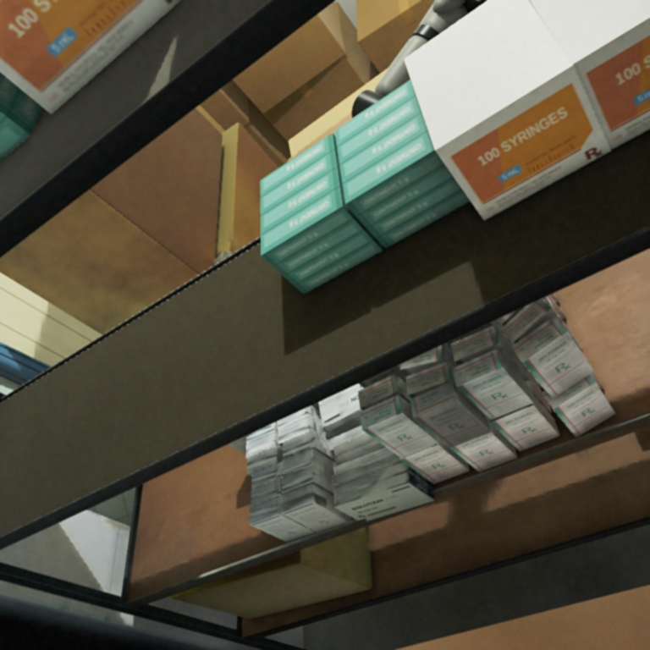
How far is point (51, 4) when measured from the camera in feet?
1.83

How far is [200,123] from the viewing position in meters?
1.77

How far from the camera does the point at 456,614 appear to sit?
64.83 inches

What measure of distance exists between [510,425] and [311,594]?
74.4 cm

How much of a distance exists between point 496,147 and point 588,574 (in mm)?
1222

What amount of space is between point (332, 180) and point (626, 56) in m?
0.35

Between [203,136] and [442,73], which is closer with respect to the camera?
[442,73]

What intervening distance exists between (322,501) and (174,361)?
1.085ft

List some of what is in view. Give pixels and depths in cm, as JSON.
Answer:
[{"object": "white syringe box", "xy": [508, 68], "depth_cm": 66.7}]

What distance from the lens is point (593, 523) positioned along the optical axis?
47.97 inches

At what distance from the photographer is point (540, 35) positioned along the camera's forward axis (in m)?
0.66

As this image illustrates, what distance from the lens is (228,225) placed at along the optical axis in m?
1.60

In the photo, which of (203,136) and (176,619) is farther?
(203,136)

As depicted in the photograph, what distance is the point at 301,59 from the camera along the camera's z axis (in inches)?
108.08

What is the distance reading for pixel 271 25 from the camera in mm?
440

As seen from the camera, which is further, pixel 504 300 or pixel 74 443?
pixel 74 443

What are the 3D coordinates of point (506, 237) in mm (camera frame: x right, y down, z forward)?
(203, -98, 716)

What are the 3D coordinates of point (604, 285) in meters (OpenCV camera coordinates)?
(0.456, -0.064, 1.046)
